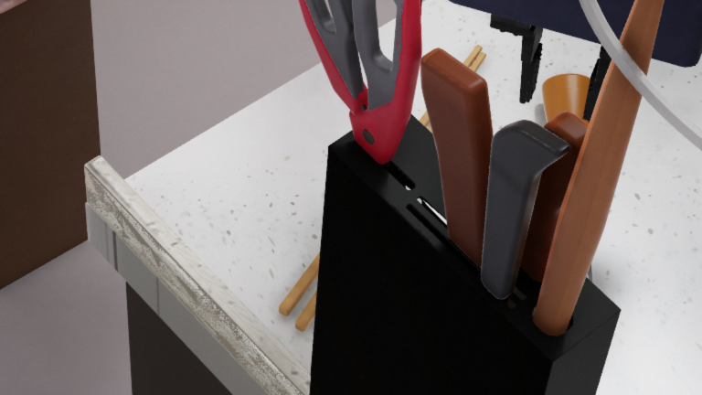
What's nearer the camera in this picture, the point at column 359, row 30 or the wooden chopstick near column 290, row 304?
point at column 359, row 30

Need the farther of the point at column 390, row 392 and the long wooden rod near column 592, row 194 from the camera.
point at column 390, row 392

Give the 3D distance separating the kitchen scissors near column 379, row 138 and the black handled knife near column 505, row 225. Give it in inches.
3.6

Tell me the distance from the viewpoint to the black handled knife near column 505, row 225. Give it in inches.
35.8

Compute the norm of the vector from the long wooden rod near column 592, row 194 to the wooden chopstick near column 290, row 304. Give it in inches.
17.2

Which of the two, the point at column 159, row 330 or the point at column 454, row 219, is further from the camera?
point at column 159, row 330

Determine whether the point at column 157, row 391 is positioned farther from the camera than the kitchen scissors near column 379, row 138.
Yes.

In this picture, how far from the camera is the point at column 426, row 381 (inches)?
41.5

